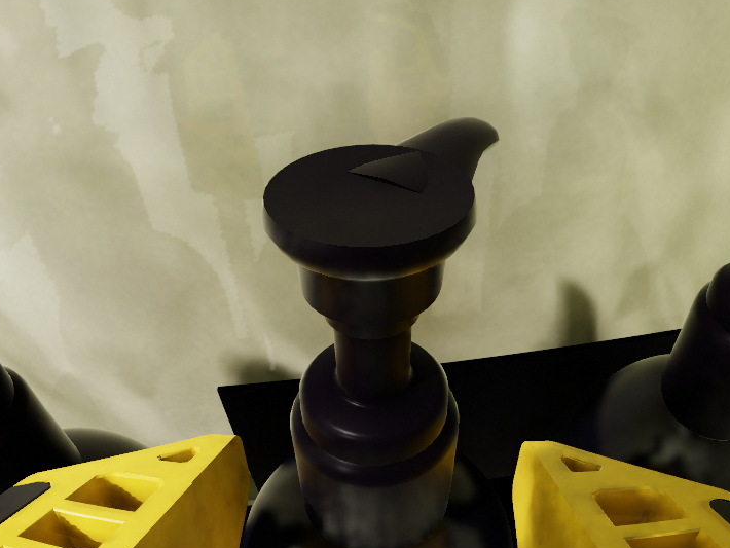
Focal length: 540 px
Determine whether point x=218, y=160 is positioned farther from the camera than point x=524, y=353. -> no
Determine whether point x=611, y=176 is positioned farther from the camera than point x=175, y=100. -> yes
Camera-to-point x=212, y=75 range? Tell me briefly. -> Roughly 101 millimeters from the viewpoint.
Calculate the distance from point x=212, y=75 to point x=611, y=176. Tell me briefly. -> About 97 millimeters apart.
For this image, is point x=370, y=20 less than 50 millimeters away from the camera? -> no
